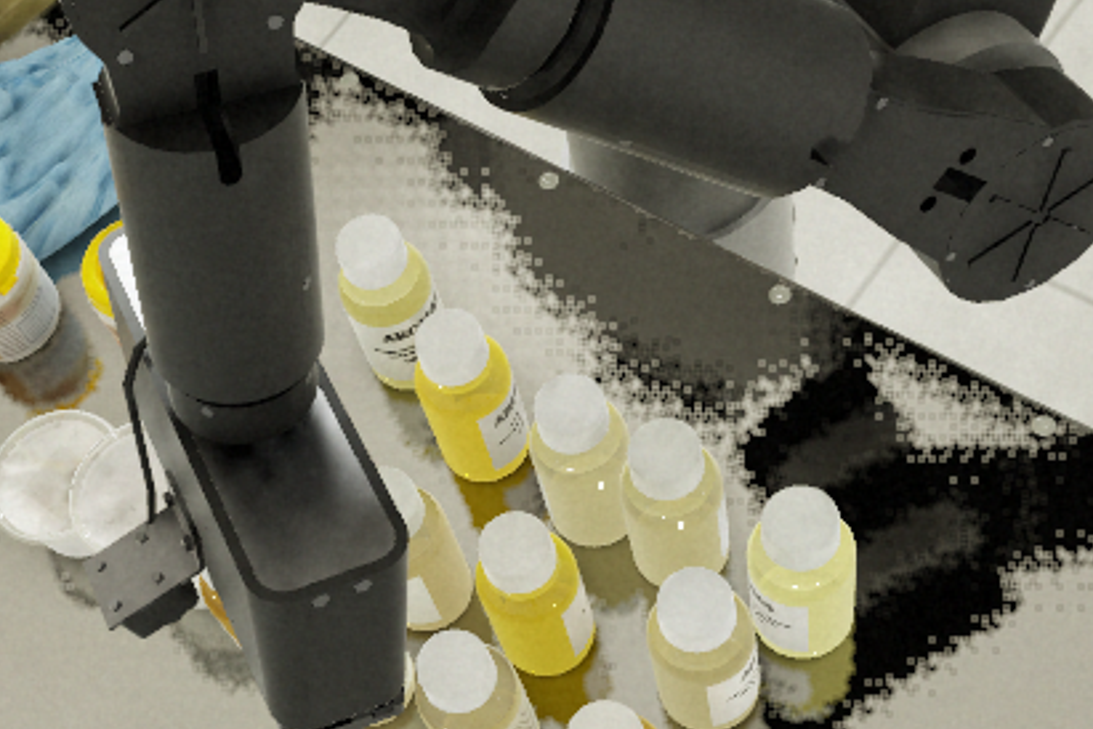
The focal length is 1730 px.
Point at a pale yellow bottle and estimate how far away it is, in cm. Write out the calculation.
Pixel: (708, 695)
Opposite edges: (654, 673), (757, 655)
Apparent span = √((757 − 654)² + (673 − 655)²) = 105 px
Real span ≈ 4.1 cm
Distance = focal length × real span / apparent span = 1730 × 4.1 / 105 = 67.6 cm
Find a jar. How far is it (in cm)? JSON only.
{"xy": [22, 312], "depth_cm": 87.4}
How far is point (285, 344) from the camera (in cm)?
44.3
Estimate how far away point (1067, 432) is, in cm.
75.0
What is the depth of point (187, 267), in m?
0.41
